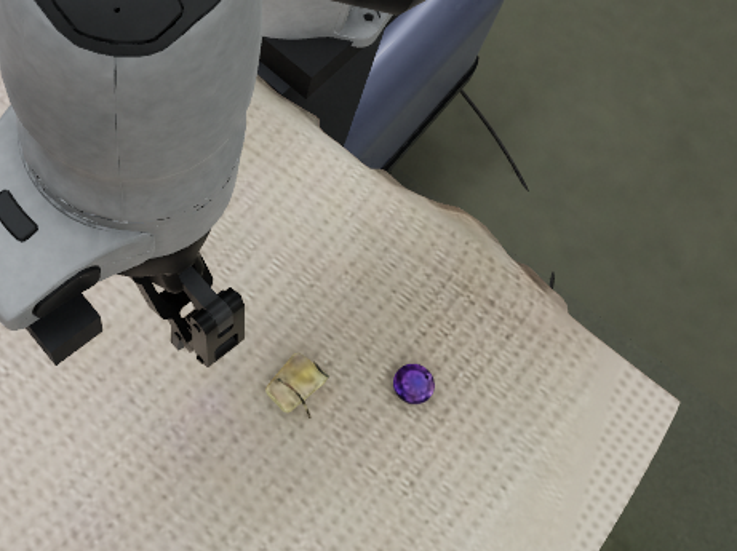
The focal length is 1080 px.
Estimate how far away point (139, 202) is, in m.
0.396
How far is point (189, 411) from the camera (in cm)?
68.7
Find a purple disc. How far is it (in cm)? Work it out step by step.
Position in the image: (410, 380)
Endpoints: (393, 384), (434, 384)
Apparent size = 434 - 393 = 41 px
Physical size ≈ 2.8 cm
Depth = focal length × physical size / apparent size = 1080 × 2.8 / 41 = 73.8 cm
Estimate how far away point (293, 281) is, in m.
0.735
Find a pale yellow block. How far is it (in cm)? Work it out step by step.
Position in the image: (283, 384)
Endpoints: (284, 411), (310, 360)
Apparent size = √((310 - 284)² + (411 - 360)²) = 57 px
Physical size ≈ 3.9 cm
Depth = focal length × physical size / apparent size = 1080 × 3.9 / 57 = 73.9 cm
